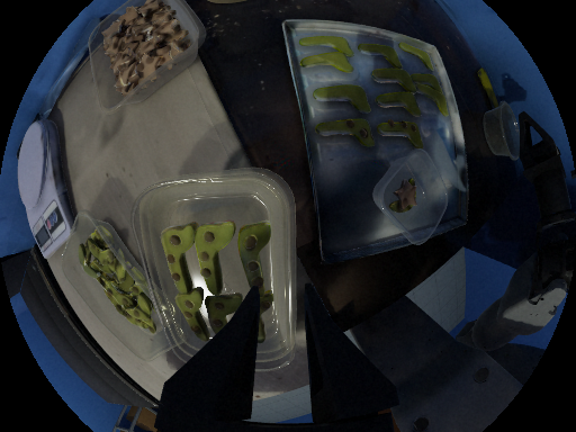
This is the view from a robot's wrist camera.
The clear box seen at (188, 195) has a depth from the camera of 15.2 centimetres.
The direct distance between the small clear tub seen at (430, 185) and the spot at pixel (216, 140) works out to 25.7 centimetres.
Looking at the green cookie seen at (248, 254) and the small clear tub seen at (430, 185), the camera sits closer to the green cookie.
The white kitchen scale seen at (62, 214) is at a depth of 15.1 centimetres.
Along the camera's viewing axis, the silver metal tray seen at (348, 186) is 21.8 centimetres out.
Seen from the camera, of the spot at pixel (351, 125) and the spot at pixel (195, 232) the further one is the spot at pixel (351, 125).
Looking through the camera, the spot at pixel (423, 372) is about 23.6 centimetres away.
